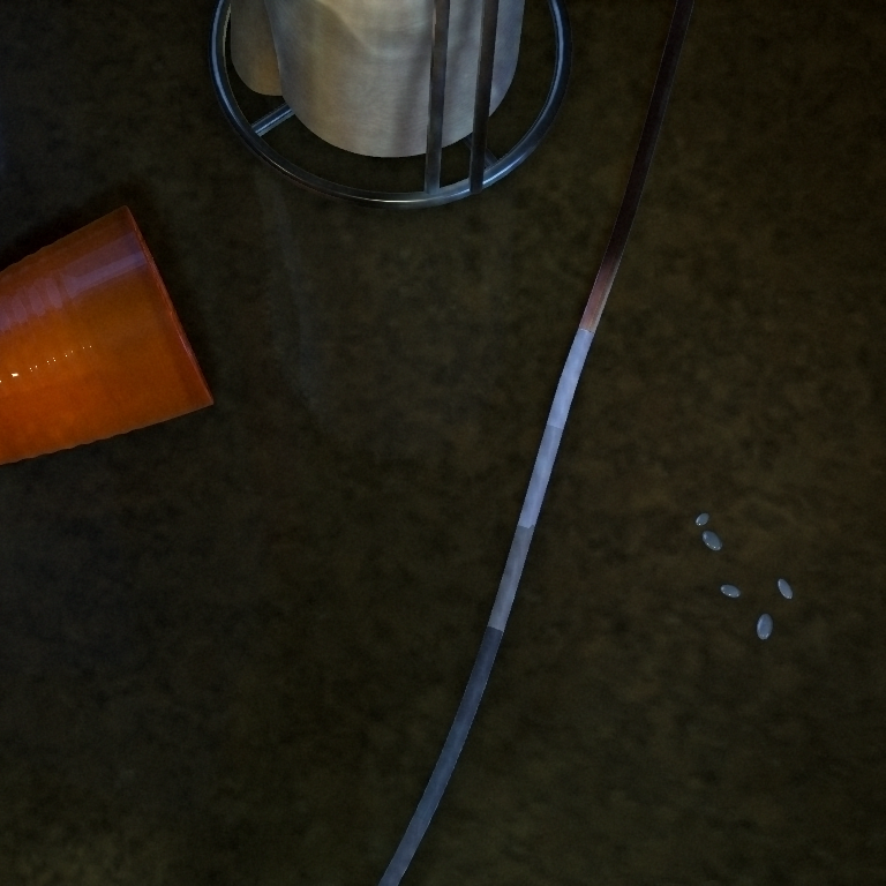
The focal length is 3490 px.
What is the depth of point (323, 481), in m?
1.241
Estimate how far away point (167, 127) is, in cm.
129.0
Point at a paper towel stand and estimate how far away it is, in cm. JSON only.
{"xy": [435, 107], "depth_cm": 120.3}
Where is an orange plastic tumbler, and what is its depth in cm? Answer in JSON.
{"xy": [68, 347], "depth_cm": 118.7}
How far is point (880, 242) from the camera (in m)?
1.266
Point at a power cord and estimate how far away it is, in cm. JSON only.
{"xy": [543, 465], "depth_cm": 118.7}
